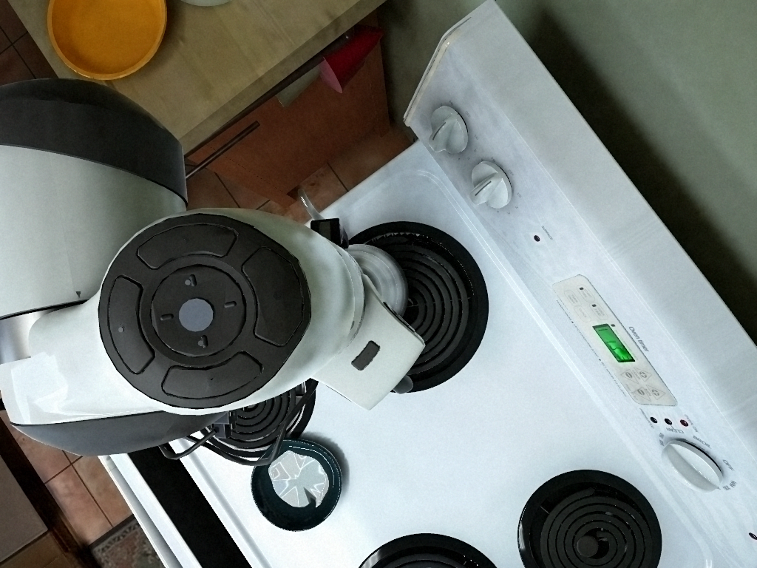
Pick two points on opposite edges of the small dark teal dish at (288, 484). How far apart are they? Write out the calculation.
Physical size ≈ 13.3 cm
Opposite edges: (264, 517), (331, 453)
Size in pixels = √((331 - 264)² + (517 - 453)²) = 93 px
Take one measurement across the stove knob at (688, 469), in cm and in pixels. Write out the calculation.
Physical size ≈ 3.6 cm
Opposite edges: (680, 481), (703, 451)
Size in pixels = √((703 - 680)² + (481 - 451)²) = 38 px
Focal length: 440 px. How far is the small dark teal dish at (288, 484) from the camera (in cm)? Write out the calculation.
Depth = focal length × physical size / size in pixels = 440 × 13.3 / 93 = 62.9 cm
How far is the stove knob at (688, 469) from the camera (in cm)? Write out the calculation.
Depth = focal length × physical size / size in pixels = 440 × 3.6 / 38 = 41.7 cm
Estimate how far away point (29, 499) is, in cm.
154.3
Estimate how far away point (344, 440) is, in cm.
64.1
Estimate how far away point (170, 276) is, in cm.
15.0
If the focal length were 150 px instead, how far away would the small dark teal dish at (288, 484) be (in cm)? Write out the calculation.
Depth = focal length × physical size / size in pixels = 150 × 13.3 / 93 = 21.5 cm
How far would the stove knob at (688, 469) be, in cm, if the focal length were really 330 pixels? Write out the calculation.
Depth = focal length × physical size / size in pixels = 330 × 3.6 / 38 = 31.3 cm
